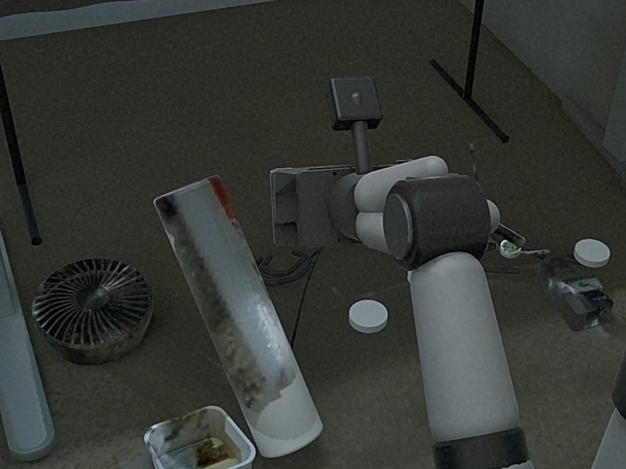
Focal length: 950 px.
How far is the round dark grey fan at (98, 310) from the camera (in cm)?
160.2
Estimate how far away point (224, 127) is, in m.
2.311
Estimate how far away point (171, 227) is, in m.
1.431
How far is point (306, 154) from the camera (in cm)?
224.3
